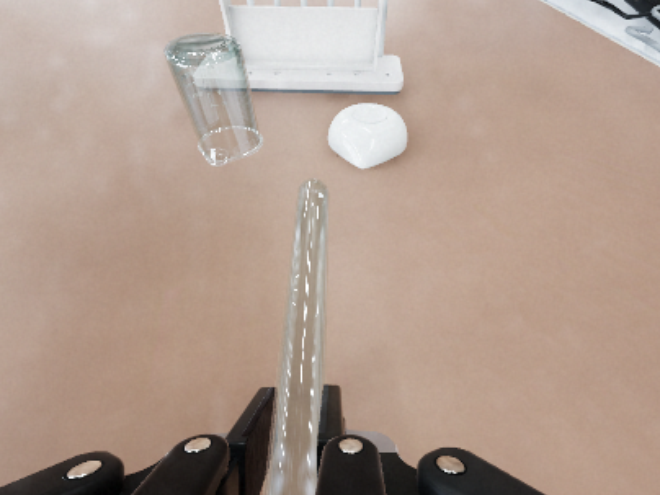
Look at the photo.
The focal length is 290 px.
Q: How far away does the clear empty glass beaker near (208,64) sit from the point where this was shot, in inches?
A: Looks like 7 inches.
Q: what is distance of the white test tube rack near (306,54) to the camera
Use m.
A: The camera is 0.30 metres from the white test tube rack near (306,54).
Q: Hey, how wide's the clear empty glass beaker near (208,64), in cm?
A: Just about 5 centimetres.
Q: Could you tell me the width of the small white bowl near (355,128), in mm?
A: Looks like 63 millimetres.
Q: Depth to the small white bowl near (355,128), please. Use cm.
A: About 22 centimetres from the camera.
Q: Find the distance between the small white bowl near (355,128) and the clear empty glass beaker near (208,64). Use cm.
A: Close to 11 centimetres.
